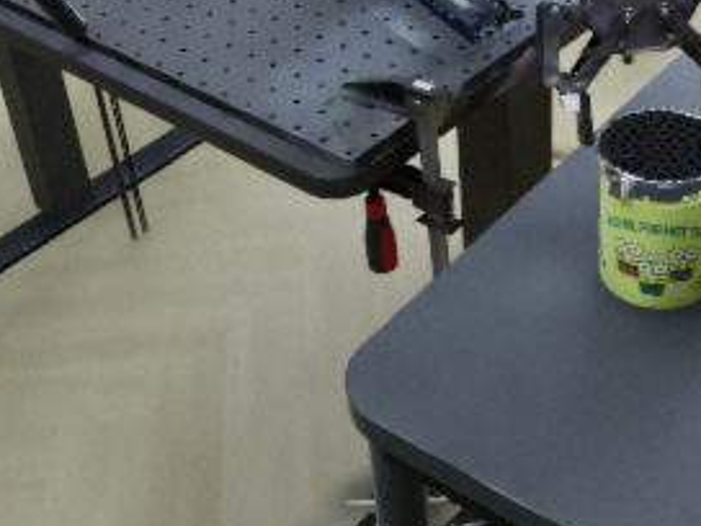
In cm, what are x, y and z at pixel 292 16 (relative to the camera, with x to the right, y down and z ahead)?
(-5.5, -23.5, 125.6)

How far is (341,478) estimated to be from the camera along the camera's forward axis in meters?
1.816

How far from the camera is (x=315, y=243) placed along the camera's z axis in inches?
86.50

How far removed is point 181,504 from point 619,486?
106.3 cm

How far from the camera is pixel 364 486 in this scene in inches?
70.95

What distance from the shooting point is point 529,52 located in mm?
1194

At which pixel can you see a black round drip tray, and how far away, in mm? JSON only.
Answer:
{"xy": [668, 174], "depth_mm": 888}

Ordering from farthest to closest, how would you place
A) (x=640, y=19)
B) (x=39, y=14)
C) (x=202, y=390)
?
(x=202, y=390) → (x=39, y=14) → (x=640, y=19)

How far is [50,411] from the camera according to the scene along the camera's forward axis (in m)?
1.958

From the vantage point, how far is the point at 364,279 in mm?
2118

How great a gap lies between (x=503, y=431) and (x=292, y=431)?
103.3 centimetres

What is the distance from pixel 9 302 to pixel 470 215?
3.192 ft

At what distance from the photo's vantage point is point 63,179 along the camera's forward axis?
7.367 feet

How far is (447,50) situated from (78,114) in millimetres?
1504

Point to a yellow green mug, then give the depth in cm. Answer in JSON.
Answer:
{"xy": [663, 246], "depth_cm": 91.1}

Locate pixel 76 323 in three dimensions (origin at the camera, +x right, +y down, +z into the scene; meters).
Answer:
(-0.432, 0.094, 2.099)

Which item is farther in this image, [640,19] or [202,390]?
[202,390]

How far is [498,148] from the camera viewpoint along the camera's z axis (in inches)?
54.09

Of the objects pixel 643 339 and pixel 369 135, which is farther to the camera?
pixel 369 135
